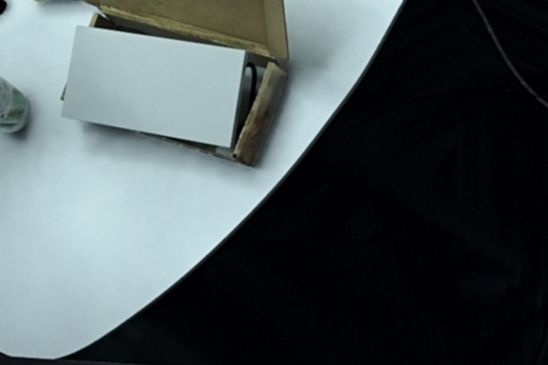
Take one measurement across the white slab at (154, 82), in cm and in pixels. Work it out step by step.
True size ≈ 11.3 cm
Endpoints: (147, 132), (162, 38)
Apparent size = √((162 − 147)² + (132 − 38)²) = 95 px
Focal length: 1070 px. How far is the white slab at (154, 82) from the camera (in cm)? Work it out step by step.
Depth = focal length × true size ÷ apparent size = 1070 × 11.3 ÷ 95 = 127.3 cm
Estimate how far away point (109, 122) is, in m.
1.29
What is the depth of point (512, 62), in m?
1.95
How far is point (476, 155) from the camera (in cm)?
192.3
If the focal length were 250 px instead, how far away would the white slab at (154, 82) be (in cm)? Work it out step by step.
Depth = focal length × true size ÷ apparent size = 250 × 11.3 ÷ 95 = 29.7 cm
